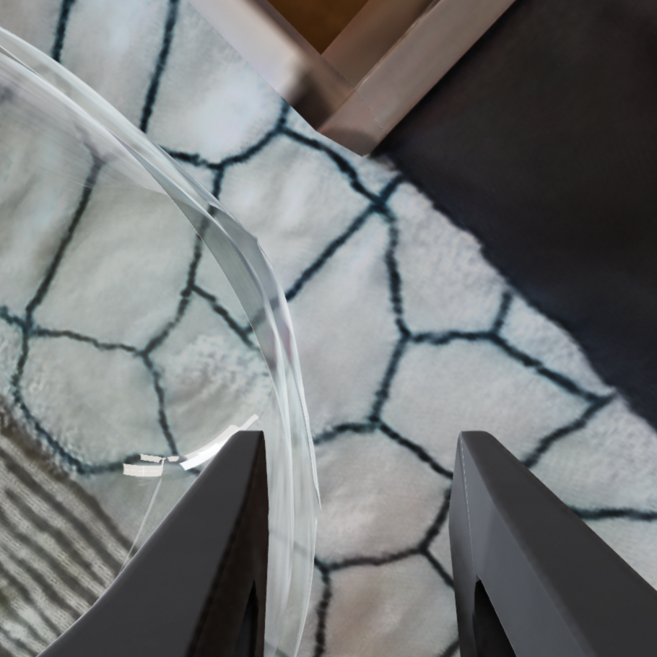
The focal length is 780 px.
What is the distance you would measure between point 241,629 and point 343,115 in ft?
0.172

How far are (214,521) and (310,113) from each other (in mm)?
40

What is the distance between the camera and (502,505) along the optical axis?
0.207 ft

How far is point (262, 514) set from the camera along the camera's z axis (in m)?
0.080

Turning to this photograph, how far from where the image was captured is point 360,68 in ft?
0.246

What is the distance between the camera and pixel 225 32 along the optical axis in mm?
77

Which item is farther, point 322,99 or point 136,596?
point 322,99

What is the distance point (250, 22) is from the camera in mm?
77

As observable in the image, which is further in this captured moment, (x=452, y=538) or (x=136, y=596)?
(x=452, y=538)

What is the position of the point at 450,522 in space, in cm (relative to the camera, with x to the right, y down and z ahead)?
(1.3, 2.1, 8.7)

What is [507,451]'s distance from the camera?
75 mm

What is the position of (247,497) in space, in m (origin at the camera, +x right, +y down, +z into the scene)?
(-0.007, 0.014, 0.065)

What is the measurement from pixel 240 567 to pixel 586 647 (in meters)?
0.027

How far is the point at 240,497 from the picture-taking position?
2.54 inches

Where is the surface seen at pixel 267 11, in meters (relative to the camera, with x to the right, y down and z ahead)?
(-0.006, -0.031, 0.076)

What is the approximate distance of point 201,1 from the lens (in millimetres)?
77

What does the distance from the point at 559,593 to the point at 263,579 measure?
38mm

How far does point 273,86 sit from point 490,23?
0.209ft

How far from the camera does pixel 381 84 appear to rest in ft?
0.288
